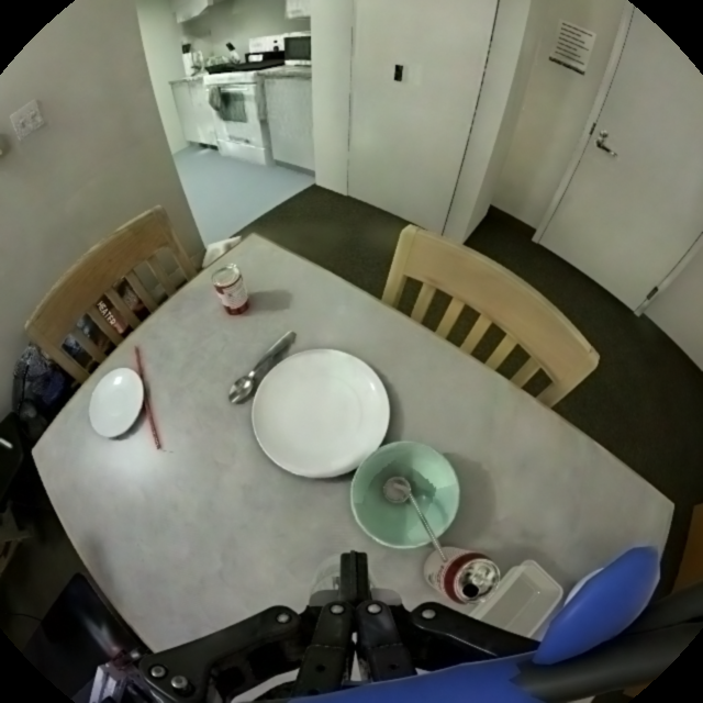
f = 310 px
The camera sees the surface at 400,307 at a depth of one thousand five hundred thirty-one millimetres.
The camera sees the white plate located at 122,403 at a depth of four hundred forty-nine millimetres.
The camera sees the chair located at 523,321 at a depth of four hundred eighty-one millimetres.
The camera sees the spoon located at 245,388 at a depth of four hundred eighty millimetres.
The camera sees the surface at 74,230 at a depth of eight hundred sixty-six millimetres.
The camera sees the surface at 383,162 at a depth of one thousand six hundred forty-six millimetres.
